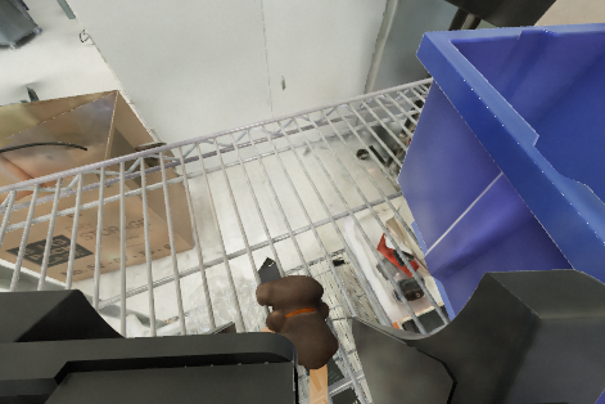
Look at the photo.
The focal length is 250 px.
(1) In the camera on the hand, pixel (470, 187) is how much up or down from the gripper center line?
a: down 76 mm b: up 76 mm
Solution: b
(2) Looking down from my wrist, is pixel (470, 187) off to my left?
a: No b: Yes
Solution: a
(3) How far apart sideways are the gripper tips and pixel (595, 157), and in what direction?
a: right 206 mm b: left 206 mm
Solution: a
(4) Ignoring left-right and up-down, how far ahead of the fingers along the gripper's axis is the brown plush toy at (294, 314)?
Solution: 19 mm.
(5) camera view, up or down, to get the fingers pointed at pixel (595, 157)
a: down b: up
Solution: b
(6) Looking at the gripper, is pixel (581, 64) off to its left or its right?
a: left b: right
Solution: b
(7) Would the gripper still be short of pixel (470, 187) after advancing 40 mm in the direction it points?
a: No b: Yes
Solution: a
